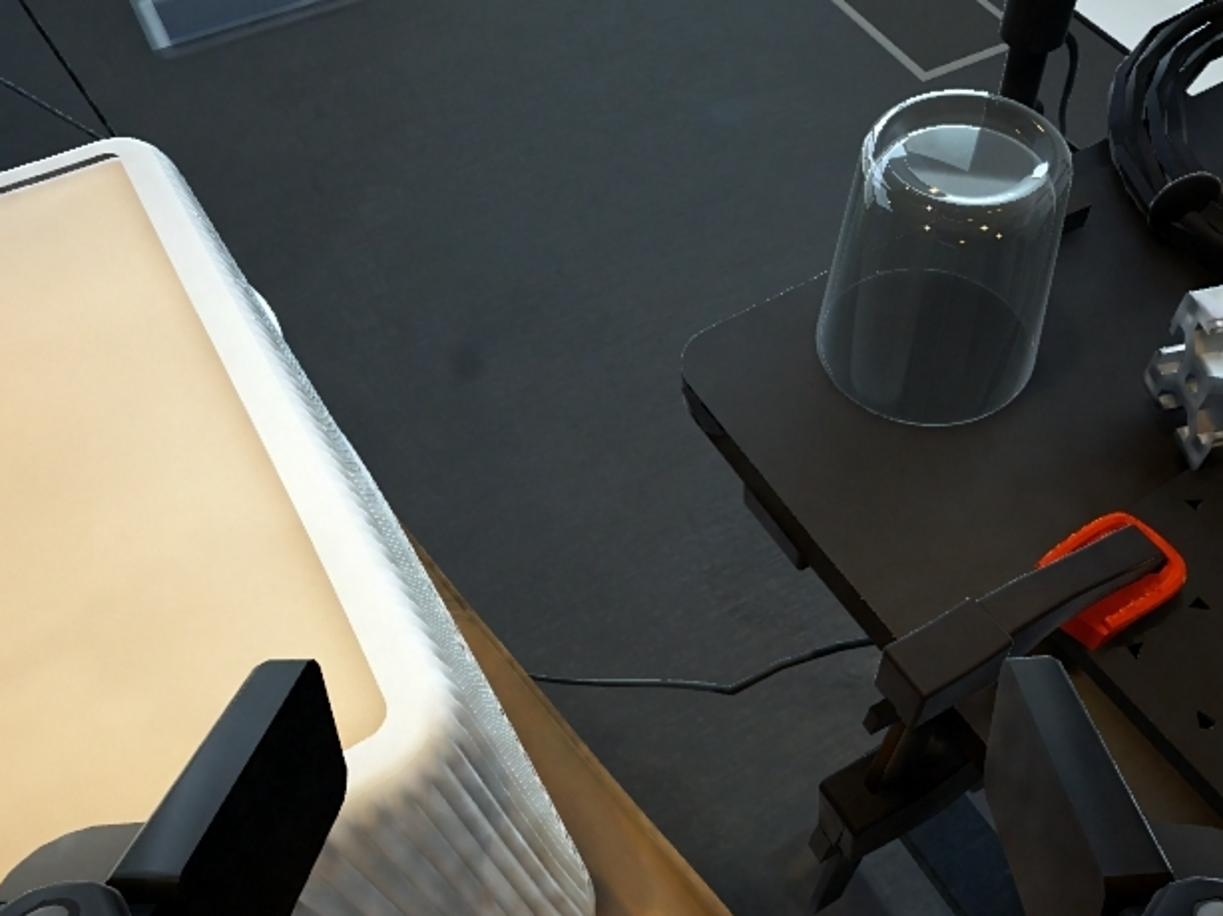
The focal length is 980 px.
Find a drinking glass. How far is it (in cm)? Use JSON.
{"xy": [959, 249], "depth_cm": 27.4}
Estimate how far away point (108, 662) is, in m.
0.217
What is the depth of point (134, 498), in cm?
24.3
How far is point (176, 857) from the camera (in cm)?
9.0
